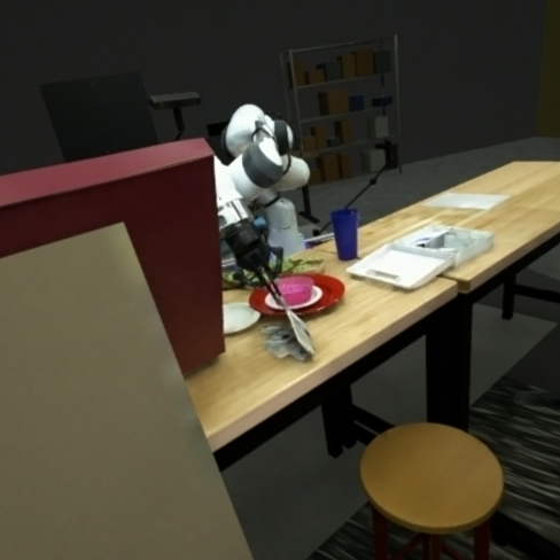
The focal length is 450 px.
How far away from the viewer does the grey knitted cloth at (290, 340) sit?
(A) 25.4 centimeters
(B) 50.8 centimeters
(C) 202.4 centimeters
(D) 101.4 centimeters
D
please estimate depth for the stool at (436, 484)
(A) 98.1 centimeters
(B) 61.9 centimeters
A
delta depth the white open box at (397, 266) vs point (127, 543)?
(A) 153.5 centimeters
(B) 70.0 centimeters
B
